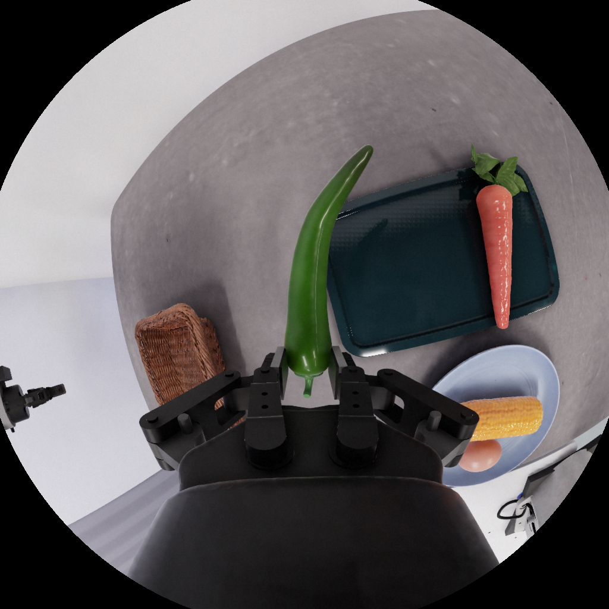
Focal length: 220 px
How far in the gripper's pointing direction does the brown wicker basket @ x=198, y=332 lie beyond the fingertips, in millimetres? 96 millimetres
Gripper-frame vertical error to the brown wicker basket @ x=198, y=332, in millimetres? down: 10 millimetres
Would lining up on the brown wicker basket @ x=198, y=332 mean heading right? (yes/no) no
